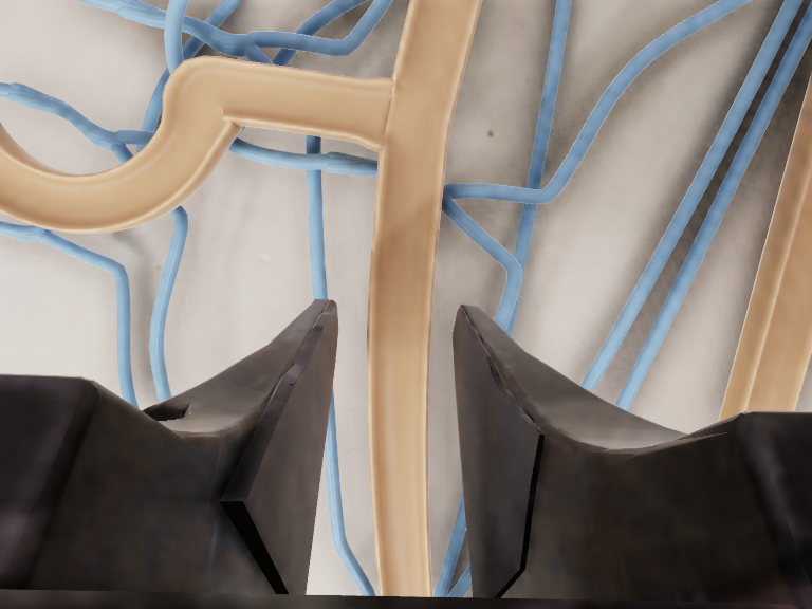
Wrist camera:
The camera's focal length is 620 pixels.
the blue hanger located at column 687, row 274 horizontal offset from tool tip (cm; use signs: + is right):
8
the surface at column 203, row 133 lateral offset from the gripper axis (cm; positive means right):
-5
approach-axis distance from the jaw tips to the surface at column 203, row 133 (cm):
3
TCP lateral offset to the surface at column 789, row 50 (cm; positive means right):
10
remaining end effector advance to the surface at column 272, row 117 (cm):
3
the surface at column 789, row 50 forward offset from the gripper tips along the approach axis (cm):
6
